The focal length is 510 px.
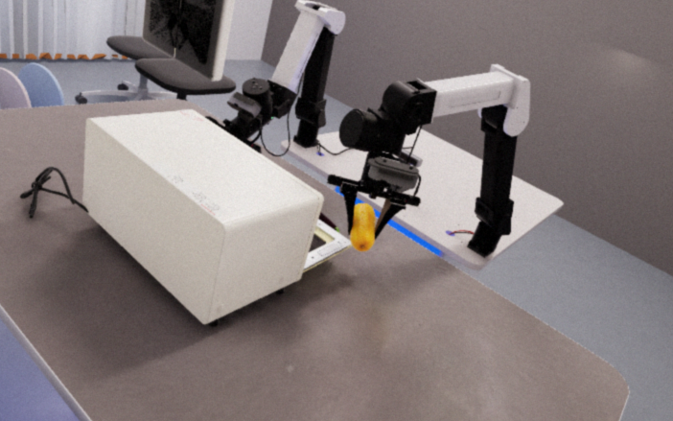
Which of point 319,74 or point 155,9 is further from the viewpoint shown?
point 319,74

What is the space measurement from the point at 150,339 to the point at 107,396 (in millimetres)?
109

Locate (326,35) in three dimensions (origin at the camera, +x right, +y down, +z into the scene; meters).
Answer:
(-0.025, -0.444, 1.289)

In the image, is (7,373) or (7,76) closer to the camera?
(7,373)

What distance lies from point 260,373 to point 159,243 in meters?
0.250

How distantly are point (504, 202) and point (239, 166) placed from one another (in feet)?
2.029

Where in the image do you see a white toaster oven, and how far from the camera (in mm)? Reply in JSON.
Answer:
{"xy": [135, 186], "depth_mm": 792}

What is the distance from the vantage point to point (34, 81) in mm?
2069

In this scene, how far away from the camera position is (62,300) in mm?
764

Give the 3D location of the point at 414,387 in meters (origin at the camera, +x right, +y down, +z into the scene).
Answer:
(0.123, 0.278, 0.798)

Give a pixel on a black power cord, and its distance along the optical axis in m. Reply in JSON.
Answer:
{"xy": [42, 180], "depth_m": 0.948}

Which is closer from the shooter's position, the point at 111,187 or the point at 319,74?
the point at 111,187

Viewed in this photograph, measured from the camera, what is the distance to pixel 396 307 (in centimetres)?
96.4

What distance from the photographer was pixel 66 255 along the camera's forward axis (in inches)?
33.41

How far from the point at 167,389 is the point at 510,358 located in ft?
1.951

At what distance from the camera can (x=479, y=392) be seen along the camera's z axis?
2.712 ft

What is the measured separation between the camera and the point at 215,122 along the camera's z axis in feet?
3.871

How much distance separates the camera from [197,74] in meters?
2.761

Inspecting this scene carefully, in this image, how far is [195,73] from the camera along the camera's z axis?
2.766 m
